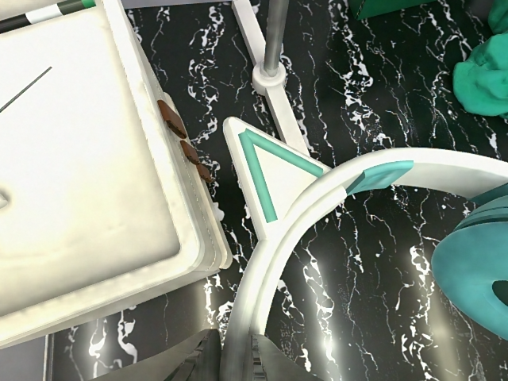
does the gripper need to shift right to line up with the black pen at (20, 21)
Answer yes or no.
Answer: no
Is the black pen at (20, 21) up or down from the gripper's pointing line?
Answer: up
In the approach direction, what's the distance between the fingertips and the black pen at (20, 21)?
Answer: around 21.9cm
